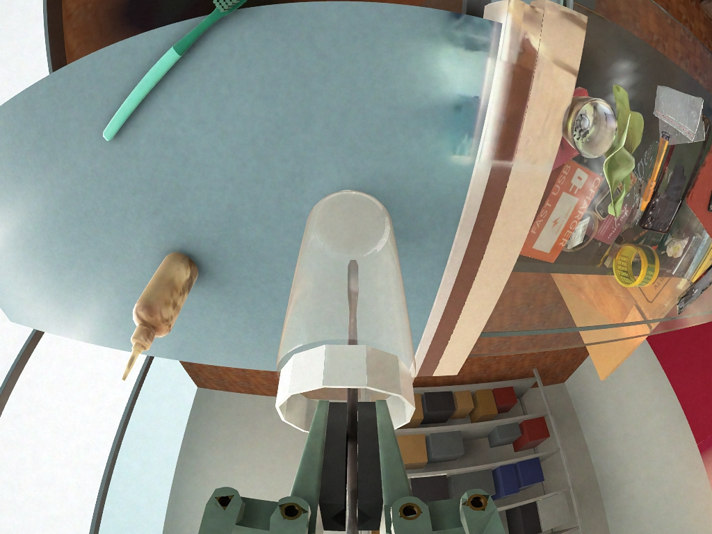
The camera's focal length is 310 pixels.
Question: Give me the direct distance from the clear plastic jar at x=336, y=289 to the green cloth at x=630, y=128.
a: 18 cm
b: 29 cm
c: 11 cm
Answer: b: 29 cm

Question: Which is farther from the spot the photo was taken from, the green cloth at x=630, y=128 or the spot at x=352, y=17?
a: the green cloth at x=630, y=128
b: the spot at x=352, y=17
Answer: a: the green cloth at x=630, y=128

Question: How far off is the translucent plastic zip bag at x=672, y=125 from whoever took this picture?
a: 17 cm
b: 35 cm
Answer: a: 17 cm

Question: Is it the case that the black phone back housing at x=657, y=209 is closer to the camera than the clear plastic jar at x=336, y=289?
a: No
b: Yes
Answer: a: No

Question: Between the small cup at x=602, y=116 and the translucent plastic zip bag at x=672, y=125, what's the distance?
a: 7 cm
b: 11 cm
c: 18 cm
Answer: b: 11 cm

